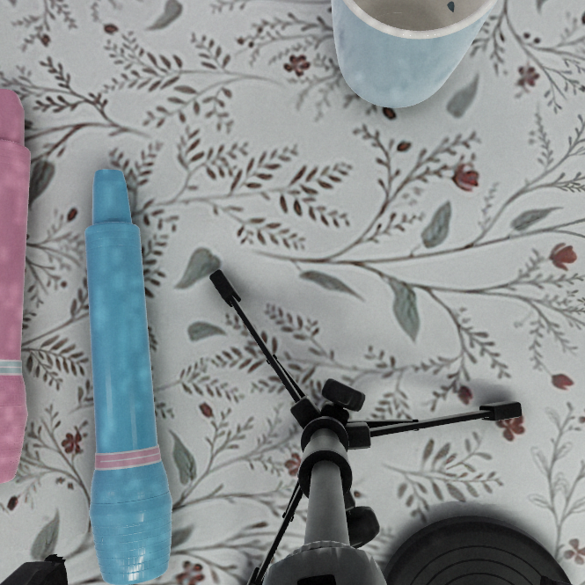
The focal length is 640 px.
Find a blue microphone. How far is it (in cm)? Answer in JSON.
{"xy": [125, 539], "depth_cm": 33.9}
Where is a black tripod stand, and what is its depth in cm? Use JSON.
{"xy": [326, 553], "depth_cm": 10.2}
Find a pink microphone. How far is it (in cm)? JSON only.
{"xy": [0, 226], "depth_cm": 37.4}
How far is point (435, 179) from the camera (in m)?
0.392
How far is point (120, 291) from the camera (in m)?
0.365
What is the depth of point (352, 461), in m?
0.379
